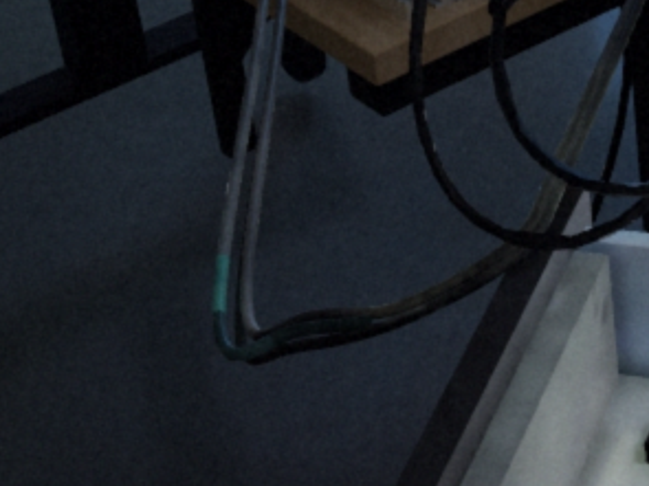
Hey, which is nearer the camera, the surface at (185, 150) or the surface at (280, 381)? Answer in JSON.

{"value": "surface at (280, 381)"}

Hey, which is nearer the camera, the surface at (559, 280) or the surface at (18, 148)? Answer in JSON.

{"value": "surface at (559, 280)"}

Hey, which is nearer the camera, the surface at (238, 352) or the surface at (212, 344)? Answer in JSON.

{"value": "surface at (238, 352)"}

